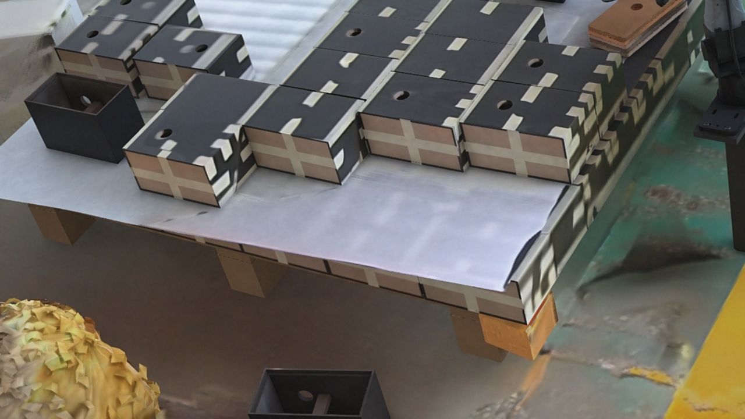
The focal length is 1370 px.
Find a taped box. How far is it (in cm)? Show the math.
Pixel: (318, 146)
Opposite edges: (298, 176), (313, 91)
Span in pixels = sqrt((313 - 298)^2 + (176 - 91)^2) = 86 px
Physical span ≈ 17.3 cm
Distance = focal length * physical span / span in pixels = 1370 * 17.3 / 86 = 275.6 cm
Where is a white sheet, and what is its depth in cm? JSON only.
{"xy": [377, 226], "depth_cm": 257.9}
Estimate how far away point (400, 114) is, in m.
2.639
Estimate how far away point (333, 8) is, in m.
3.213
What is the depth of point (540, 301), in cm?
248.0
